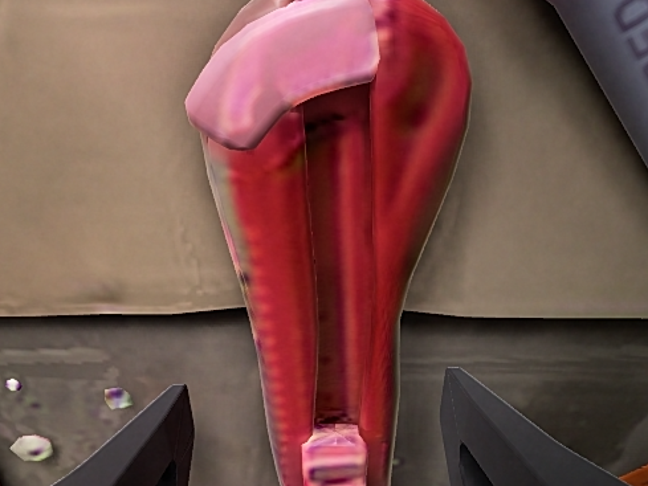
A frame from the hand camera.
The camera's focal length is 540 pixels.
Distance (the red utility knife located at <339, 270>, the surface at <166, 166>) - 38 mm.
the surface at <244, 155> camera range - 85 mm.
farther from lens, the surface at <644, 252> or the surface at <620, 54> - The surface at <644, 252>.
the surface at <184, 192> depth (from camera) - 101 mm.
the red utility knife located at <339, 270> range from camera - 103 mm.
